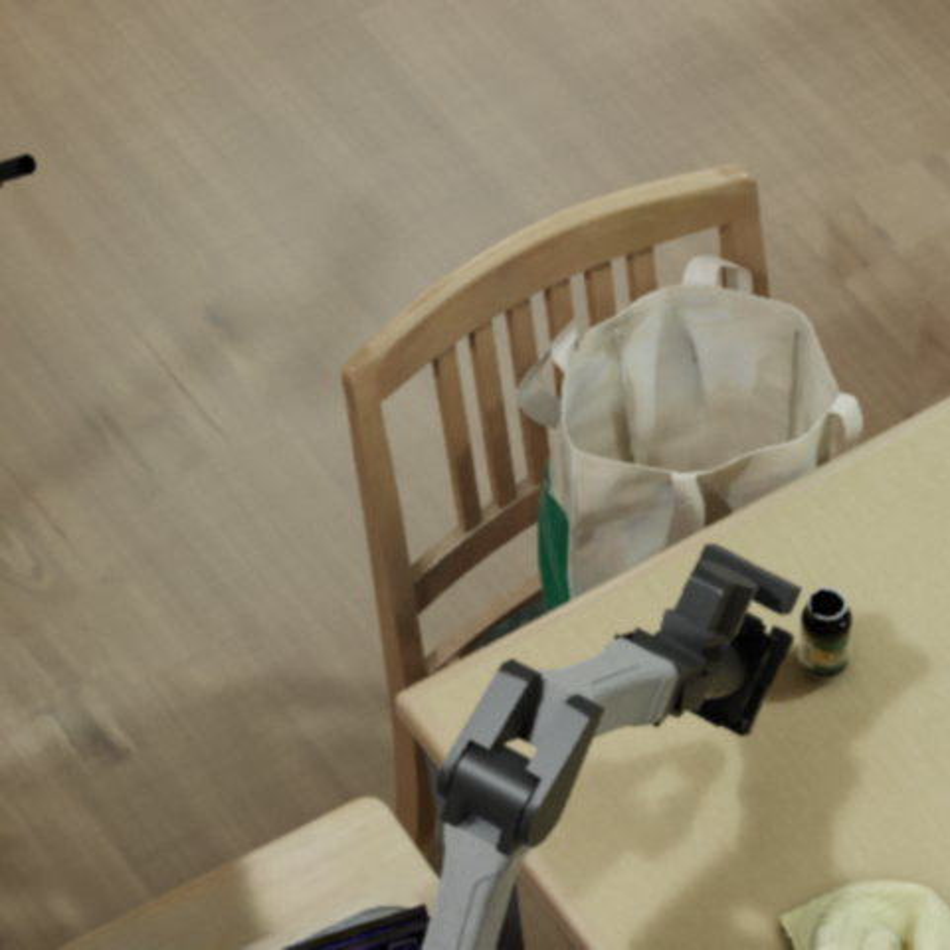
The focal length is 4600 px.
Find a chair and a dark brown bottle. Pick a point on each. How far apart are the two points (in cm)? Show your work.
Chair: at (673, 216), depth: about 449.6 cm
Dark brown bottle: at (814, 638), depth: about 420.6 cm
Offset in the image plane: about 42.1 cm
Depth offset = 449.6 - 420.6 = 29.0 cm
Straight-line distance = sqrt(offset in the image plane^2 + depth offset^2) = sqrt(42.1^2 + 29.0^2) = 51.1 cm
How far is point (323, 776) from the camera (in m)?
5.103
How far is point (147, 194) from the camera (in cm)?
561.6
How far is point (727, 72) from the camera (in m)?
5.740
